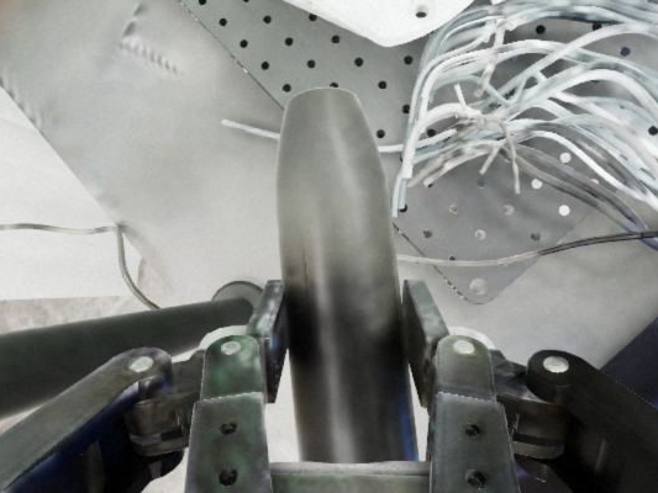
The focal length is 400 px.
> what depth is the tapered cylinder at x=317, y=159 at
11.8cm.
> Report the depth value at pixel x=217, y=184.
32.5cm.
> Is it more than 20cm from the camera to pixel x=68, y=144? True or false?
True.
> So how far away from us is pixel x=167, y=264 in this picture?
33.0cm.
> which is deeper pixel x=288, y=93 or pixel x=45, y=0
Pixel x=45, y=0.
